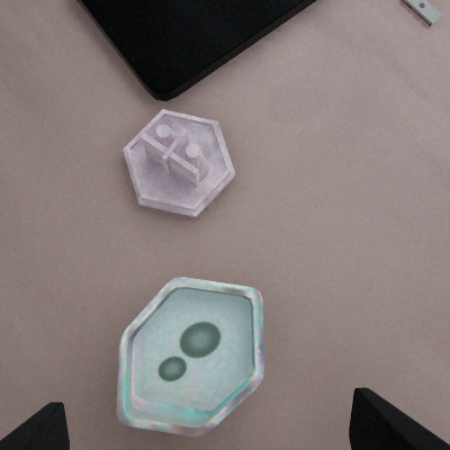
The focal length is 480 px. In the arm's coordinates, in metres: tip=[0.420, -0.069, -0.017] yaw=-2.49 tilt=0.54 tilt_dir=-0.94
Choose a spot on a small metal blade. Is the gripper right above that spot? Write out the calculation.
Small metal blade: pixel (417, 6)
Going straight down, the gripper lands at: (207, 394)
Gap right in the picture ~ 0.092 m
Gap up in the picture ~ 0.151 m
Picture right, in the arm's axes = (cos(yaw), sin(yaw)) = (cos(-2.49), sin(-2.49)) = (-0.795, -0.606)
Picture up, in the arm's axes = (-sin(yaw), cos(yaw)) = (0.606, -0.795)
Move = gap right * picture right + gap up * picture up = 0.092 * (-0.795, -0.606) + 0.151 * (0.606, -0.795) = (0.018, -0.176) m
Goal = tip + move = (0.420, -0.069) + (0.018, -0.176) = (0.438, -0.245) m
Length of the move = sqrt(0.018**2 + (-0.176)**2) = 0.177 m
Lined up (within 0.02 m)? 0.177 >= 0.02, so no
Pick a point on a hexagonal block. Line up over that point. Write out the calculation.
Hexagonal block: pixel (209, 334)
Going straight down, the gripper lands at: (207, 394)
Gap right in the picture ~ 0.001 m
Gap up in the picture ~ 0.017 m
Picture right, in the arm's axes = (cos(yaw), sin(yaw)) = (cos(-2.49), sin(-2.49)) = (-0.795, -0.606)
Picture up, in the arm's axes = (-sin(yaw), cos(yaw)) = (0.606, -0.795)
Move = gap right * picture right + gap up * picture up = 0.001 * (-0.795, -0.606) + 0.017 * (0.606, -0.795) = (0.010, -0.014) m
Goal = tip + move = (0.420, -0.069) + (0.010, -0.014) = (0.430, -0.083) m
Length of the move = sqrt(0.010**2 + (-0.014)**2) = 0.017 m
Lined up before moving (within 0.02 m)? 0.017 < 0.02, so yes
